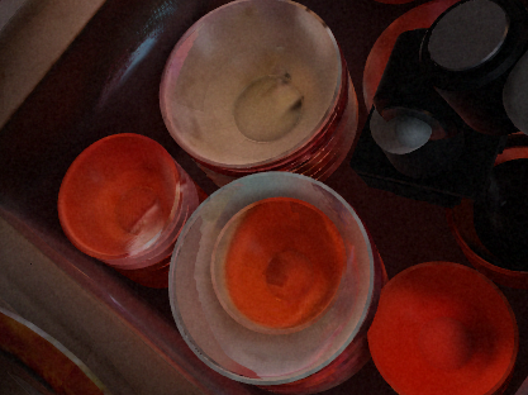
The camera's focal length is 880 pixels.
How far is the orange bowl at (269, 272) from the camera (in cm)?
70.0
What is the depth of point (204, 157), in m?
0.75
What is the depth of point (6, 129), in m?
0.69
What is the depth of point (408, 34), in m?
0.54
